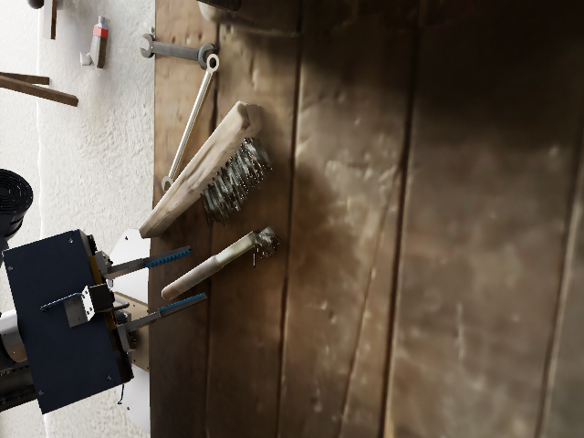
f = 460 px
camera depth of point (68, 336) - 435 millimeters
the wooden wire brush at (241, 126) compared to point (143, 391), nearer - the wooden wire brush at (241, 126)
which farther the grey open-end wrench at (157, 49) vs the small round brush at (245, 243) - the grey open-end wrench
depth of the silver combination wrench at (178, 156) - 504 millimeters
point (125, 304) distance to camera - 1108 millimeters
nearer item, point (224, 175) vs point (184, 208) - point (224, 175)
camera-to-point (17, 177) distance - 631 millimeters
